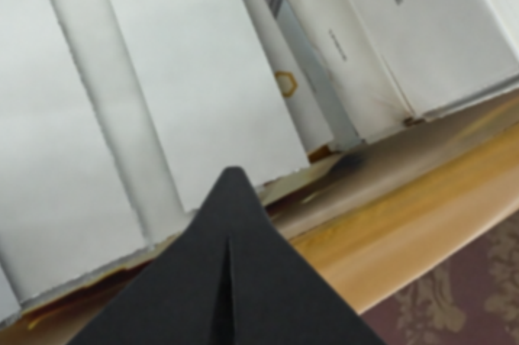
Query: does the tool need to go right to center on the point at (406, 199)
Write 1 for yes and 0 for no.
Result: 1
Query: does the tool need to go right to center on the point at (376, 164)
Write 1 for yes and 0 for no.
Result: 1
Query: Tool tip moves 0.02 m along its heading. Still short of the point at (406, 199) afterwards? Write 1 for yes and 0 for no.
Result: 1
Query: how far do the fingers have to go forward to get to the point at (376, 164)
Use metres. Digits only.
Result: 0.156
